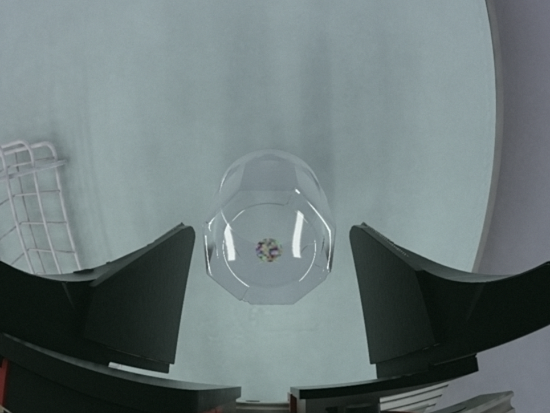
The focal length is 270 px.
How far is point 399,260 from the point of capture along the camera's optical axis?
0.283ft

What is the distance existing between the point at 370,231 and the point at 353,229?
1.8cm

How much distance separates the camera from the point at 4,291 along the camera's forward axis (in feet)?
0.096

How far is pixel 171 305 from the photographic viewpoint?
0.109 metres

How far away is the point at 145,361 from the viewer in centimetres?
8.2

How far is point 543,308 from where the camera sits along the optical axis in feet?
0.092

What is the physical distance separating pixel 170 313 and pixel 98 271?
4.6 centimetres

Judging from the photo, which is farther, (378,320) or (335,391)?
(378,320)

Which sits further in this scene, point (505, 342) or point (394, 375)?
point (394, 375)

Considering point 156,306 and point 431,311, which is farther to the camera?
point 156,306

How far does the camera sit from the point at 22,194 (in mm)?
184

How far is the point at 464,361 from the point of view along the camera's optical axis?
0.060 metres

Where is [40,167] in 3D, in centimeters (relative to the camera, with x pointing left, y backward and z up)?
(18.5, -15.5, 3.2)

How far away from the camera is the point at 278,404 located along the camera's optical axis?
84 mm

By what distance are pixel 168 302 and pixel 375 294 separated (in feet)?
0.294

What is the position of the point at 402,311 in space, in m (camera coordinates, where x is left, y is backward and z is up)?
(-0.044, -0.081, -0.036)

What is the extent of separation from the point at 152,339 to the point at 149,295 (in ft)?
0.059

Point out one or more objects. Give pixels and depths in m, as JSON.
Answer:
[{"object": "clear cup", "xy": [275, 240], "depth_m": 0.126}]
